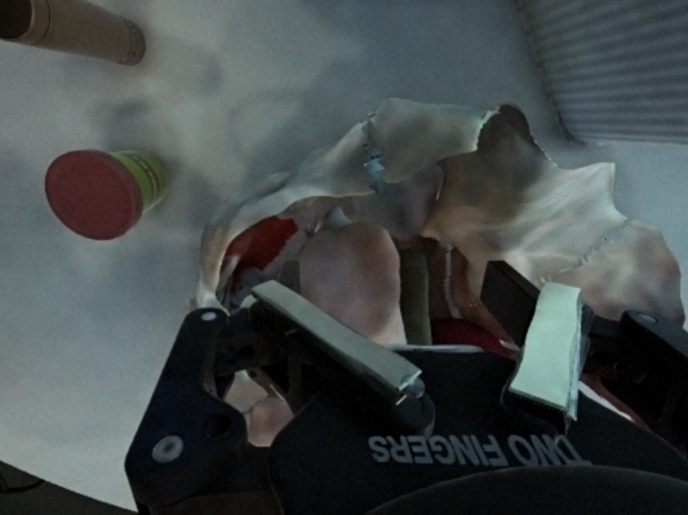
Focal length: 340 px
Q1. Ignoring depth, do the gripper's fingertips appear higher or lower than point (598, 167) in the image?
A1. In the image, the gripper's fingertips appear lower than point (598, 167).

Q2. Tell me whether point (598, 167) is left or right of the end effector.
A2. From what I can see, right.

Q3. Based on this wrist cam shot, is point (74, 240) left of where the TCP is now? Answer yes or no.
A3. yes

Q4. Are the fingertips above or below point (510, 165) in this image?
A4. In the image, the fingertips are below point (510, 165).

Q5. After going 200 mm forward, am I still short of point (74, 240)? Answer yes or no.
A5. no

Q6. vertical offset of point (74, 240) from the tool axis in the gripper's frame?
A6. Shift 20 mm down.

